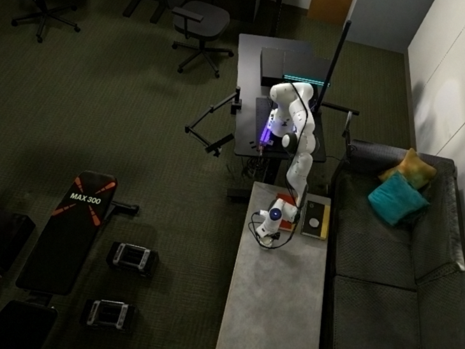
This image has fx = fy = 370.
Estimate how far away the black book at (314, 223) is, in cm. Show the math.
Physical span ≈ 24.2 cm
Opposite edges: (312, 237), (319, 203)
Span in pixels = √((319 − 312)² + (237 − 203)²) = 35 px
Distance = focal length × physical span ÷ span in pixels = 370 × 24.2 ÷ 35 = 255.8 cm
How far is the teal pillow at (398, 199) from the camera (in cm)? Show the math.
Physical span ≈ 30.0 cm
Opposite edges: (380, 217), (413, 186)
Span in pixels = √((413 − 380)² + (217 − 186)²) = 45 px
Distance = focal length × physical span ÷ span in pixels = 370 × 30.0 ÷ 45 = 246.7 cm
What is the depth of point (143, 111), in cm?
333.8
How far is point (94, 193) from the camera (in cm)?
239.6
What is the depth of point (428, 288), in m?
2.245
